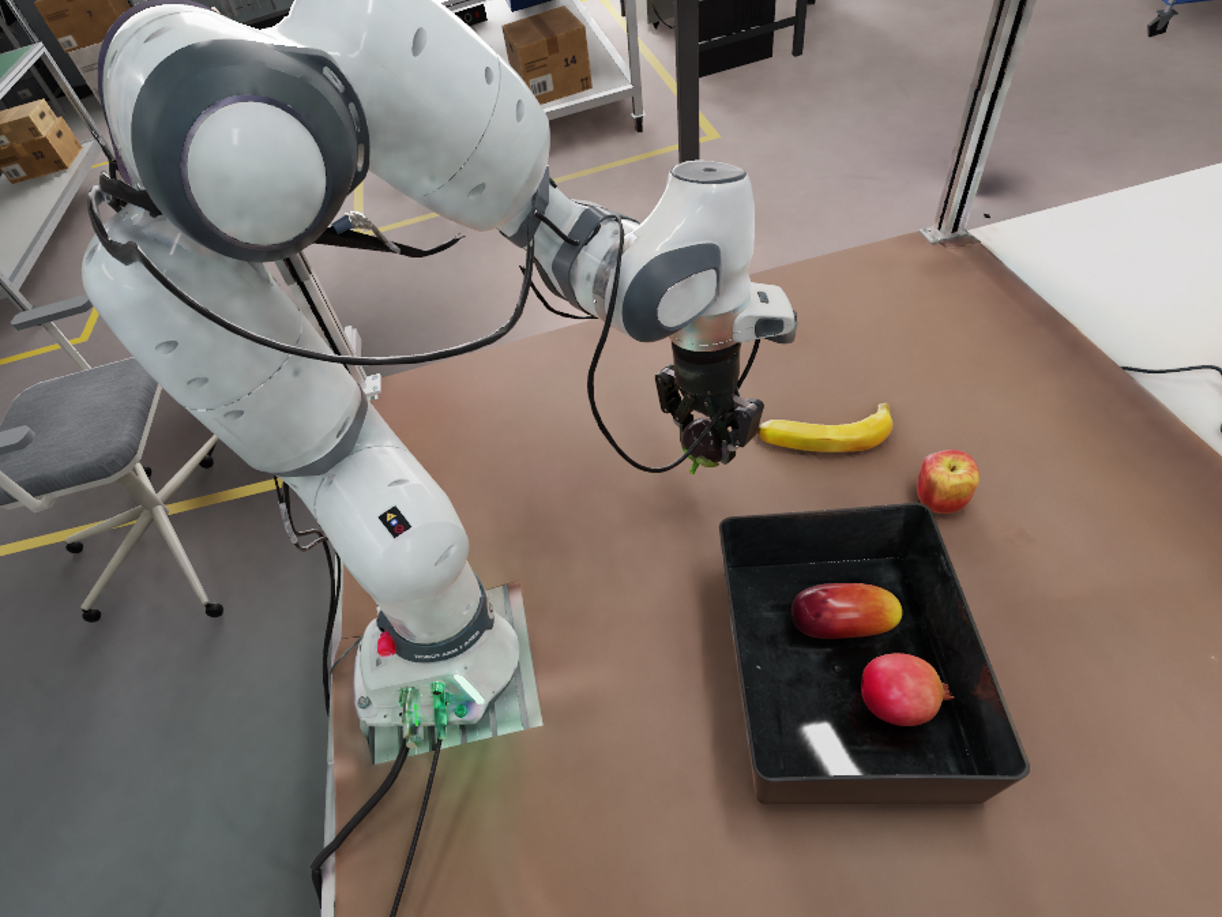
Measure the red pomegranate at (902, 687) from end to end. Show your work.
True span ≈ 7.8 cm
Opposite edges: (874, 713), (929, 664)
Apparent span = √((929 - 874)² + (713 - 664)²) = 74 px
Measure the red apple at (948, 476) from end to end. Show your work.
True span ≈ 8.4 cm
Opposite edges: (948, 449), (948, 513)
Apparent span = 513 - 449 = 64 px
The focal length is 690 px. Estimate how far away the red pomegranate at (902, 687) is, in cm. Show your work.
Distance = focal length · true span / apparent span = 690 · 7.8 / 74 = 72.7 cm
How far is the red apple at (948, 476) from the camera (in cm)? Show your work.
Distance = focal length · true span / apparent span = 690 · 8.4 / 64 = 90.6 cm
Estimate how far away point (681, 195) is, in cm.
62.3
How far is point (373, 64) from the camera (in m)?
0.394
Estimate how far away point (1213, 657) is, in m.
0.747
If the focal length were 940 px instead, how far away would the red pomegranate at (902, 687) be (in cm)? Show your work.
Distance = focal length · true span / apparent span = 940 · 7.8 / 74 = 99.1 cm
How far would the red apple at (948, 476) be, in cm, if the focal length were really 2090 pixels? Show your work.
Distance = focal length · true span / apparent span = 2090 · 8.4 / 64 = 274.3 cm
